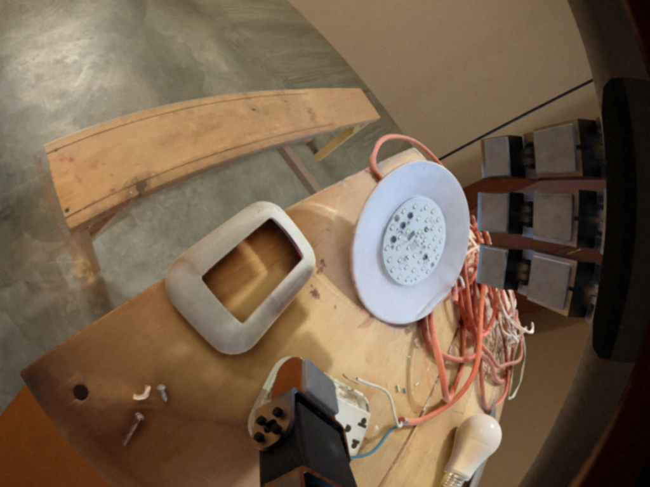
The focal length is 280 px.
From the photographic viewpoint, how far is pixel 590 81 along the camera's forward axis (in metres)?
0.824

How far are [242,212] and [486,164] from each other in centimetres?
17.0

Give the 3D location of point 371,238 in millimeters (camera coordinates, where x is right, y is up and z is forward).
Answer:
(38, 4, 227)

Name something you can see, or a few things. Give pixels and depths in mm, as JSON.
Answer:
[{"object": "white round led lamp", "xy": [421, 251], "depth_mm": 257}, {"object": "white outlet cover plate", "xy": [181, 293], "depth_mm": 133}, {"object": "white light bulb", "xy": [464, 461], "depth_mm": 221}]

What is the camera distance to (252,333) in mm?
149

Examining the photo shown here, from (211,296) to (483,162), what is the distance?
0.198 meters

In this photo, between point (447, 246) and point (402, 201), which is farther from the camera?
point (447, 246)

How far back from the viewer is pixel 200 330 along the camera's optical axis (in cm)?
14.0

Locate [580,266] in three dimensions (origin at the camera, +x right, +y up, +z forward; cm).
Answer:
(13.6, -1.2, 10.7)

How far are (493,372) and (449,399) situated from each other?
6.94 inches

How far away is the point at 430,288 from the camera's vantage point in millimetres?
274

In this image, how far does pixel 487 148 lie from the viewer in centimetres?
16.8

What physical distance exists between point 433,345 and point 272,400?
19.9 centimetres

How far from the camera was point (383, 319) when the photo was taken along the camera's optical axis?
243 millimetres

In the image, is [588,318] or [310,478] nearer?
[310,478]

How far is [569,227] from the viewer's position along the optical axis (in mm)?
113

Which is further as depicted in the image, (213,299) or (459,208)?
(459,208)

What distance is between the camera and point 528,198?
15.4 cm
